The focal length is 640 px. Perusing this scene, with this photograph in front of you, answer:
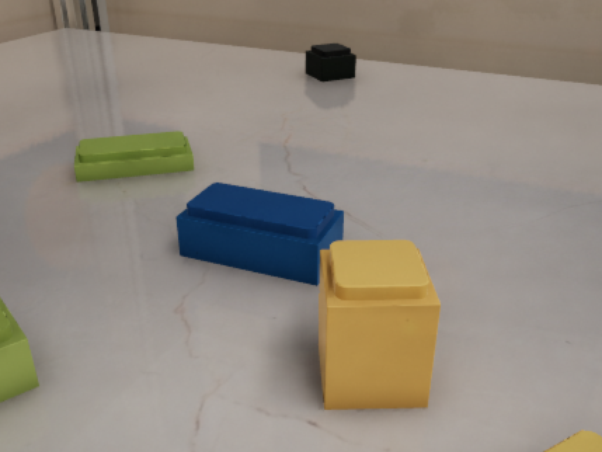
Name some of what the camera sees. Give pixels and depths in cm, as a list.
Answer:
- small black toy brick (330, 62): 52.2 cm
- small yellow-orange toy brick (389, 361): 18.5 cm
- green toy brick (89, 153): 34.4 cm
- long blue toy brick (299, 237): 25.0 cm

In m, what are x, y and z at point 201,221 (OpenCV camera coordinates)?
(-0.041, -0.002, 0.263)

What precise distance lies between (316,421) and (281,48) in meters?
0.566

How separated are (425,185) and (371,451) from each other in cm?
19.0

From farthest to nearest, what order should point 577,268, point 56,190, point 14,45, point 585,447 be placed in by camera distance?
point 14,45, point 56,190, point 577,268, point 585,447

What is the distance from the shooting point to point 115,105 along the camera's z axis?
1.542 ft

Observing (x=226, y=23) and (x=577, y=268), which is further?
(x=226, y=23)

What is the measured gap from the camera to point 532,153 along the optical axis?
1.262ft

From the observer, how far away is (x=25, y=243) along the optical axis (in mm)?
286

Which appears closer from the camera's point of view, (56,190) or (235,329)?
(235,329)

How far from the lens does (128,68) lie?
57.1cm

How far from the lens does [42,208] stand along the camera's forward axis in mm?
318

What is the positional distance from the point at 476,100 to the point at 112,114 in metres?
0.268

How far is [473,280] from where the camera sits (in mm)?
259

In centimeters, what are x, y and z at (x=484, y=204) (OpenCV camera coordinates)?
(9.3, -1.1, 32.2)

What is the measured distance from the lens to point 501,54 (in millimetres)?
598

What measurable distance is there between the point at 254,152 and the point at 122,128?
10.1 cm

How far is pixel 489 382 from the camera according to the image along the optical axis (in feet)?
0.672
